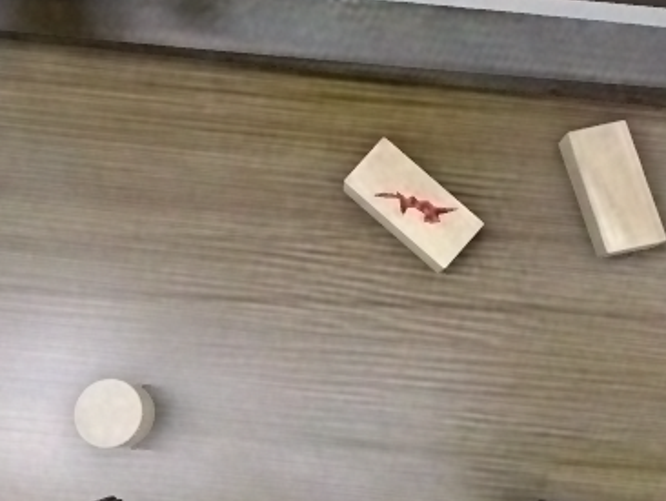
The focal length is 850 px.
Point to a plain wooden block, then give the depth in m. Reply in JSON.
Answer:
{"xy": [606, 177], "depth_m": 0.404}

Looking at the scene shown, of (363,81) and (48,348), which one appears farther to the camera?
(363,81)

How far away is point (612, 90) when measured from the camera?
429 millimetres

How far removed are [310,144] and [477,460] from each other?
0.552ft

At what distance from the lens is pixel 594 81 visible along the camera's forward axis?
1.406 ft

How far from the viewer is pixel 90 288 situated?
0.400 meters

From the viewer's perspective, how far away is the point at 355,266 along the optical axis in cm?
40.6

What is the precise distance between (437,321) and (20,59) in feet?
0.802

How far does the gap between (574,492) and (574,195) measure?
13.9 centimetres

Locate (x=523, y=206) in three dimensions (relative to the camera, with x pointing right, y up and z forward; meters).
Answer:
(0.092, 0.021, 0.414)

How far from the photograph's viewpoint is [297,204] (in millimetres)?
411

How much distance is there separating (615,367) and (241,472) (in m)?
0.180

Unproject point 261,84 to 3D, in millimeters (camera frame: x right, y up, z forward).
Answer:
(-36, 83, 424)

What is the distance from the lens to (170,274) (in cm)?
40.2

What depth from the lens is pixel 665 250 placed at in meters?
0.412

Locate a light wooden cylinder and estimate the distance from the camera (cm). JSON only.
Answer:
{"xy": [111, 423], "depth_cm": 35.8}

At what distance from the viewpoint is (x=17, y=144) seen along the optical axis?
41.4cm
